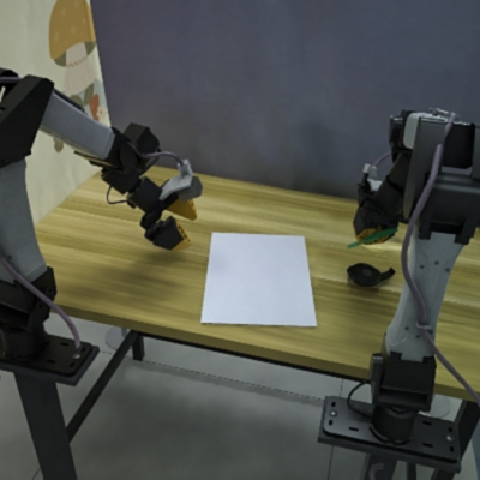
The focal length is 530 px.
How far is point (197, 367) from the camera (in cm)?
184.4
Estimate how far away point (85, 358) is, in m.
0.868
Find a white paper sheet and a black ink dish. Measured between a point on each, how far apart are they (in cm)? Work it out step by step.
White paper sheet: pixel (274, 281), depth ~ 108.3 cm
Black ink dish: pixel (371, 275), depth ~ 112.1 cm
Gap in the image plane ~ 20.6 cm
Depth gap = 112.1 - 108.3 = 3.8 cm
Distance = sqrt(gap in the image plane**2 + depth gap**2) = sqrt(20.6**2 + 3.8**2) = 20.9 cm
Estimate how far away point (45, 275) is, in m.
0.815
